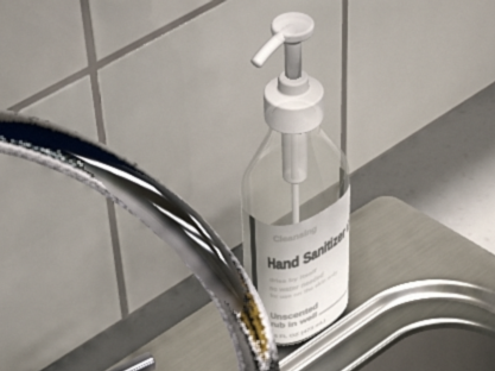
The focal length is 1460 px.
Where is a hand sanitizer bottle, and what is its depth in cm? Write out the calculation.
Location: (305, 219)
Opposite edges: (242, 178), (350, 178)
Size in pixels = 350 - 242 = 108 px
Physical size ≈ 6.6 cm
Depth = focal length * physical size / size in pixels = 1460 * 6.6 / 108 = 89.2 cm
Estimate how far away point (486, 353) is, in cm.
96.5
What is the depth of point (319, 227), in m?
0.879
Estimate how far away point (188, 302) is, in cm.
98.0
